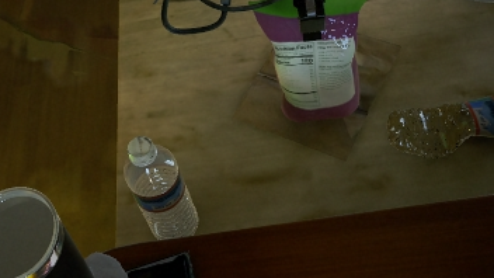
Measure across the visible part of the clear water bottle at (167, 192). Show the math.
Physical size ≈ 5.9 cm
Endpoints: (138, 205), (185, 185)
Size in the image = √((185 − 138)² + (205 − 185)²) = 51 px
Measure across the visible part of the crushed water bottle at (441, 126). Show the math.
Physical size ≈ 6.6 cm
Endpoints: (439, 106), (446, 157)
Size in the image = √((446 − 439)² + (157 − 106)²) = 51 px
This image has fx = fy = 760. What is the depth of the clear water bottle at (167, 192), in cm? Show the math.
Depth = focal length × physical size / size in the image = 760 × 5.9 / 51 = 87.9 cm
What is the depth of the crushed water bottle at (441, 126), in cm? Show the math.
Depth = focal length × physical size / size in the image = 760 × 6.6 / 51 = 98.4 cm
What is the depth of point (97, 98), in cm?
229.2
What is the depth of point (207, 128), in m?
1.064
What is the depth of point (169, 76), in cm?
113.8
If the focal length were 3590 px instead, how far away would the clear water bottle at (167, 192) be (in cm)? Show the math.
Depth = focal length × physical size / size in the image = 3590 × 5.9 / 51 = 415.3 cm
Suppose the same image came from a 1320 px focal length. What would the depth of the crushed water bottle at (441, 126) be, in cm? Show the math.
Depth = focal length × physical size / size in the image = 1320 × 6.6 / 51 = 170.8 cm
